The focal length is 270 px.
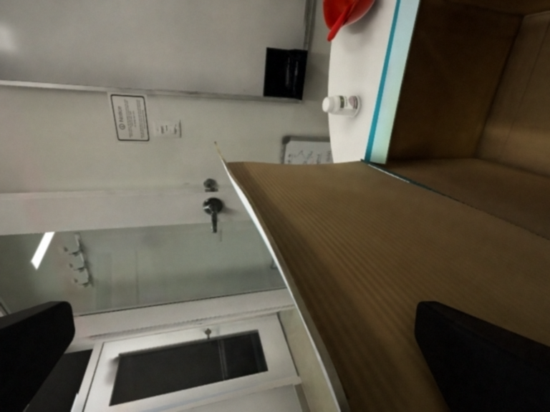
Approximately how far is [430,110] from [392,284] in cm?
26.6

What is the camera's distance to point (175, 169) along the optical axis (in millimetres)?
1365

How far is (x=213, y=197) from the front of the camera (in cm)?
123.3

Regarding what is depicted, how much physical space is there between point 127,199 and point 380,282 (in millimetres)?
1224

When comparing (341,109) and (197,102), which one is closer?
(341,109)

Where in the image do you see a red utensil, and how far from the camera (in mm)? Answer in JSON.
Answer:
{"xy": [344, 15], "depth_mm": 494}

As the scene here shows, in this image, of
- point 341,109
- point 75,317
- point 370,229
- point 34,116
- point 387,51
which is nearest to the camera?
point 370,229

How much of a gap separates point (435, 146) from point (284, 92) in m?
1.117

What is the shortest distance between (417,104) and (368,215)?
197mm

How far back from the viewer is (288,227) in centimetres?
13.2

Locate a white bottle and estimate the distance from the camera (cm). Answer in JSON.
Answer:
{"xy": [330, 104], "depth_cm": 55.0}

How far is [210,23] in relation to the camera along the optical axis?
1.124 m

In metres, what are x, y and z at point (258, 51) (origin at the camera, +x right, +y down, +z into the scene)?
(-0.072, -0.693, 1.216)

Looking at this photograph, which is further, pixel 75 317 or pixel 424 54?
pixel 75 317

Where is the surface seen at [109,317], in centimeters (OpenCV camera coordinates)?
(-90.5, 61.1, 149.2)

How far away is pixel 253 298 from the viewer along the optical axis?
5.666 ft

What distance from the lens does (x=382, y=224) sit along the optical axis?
142 millimetres

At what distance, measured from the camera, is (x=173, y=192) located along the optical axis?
3.877 feet

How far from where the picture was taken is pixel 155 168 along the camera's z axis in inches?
52.57
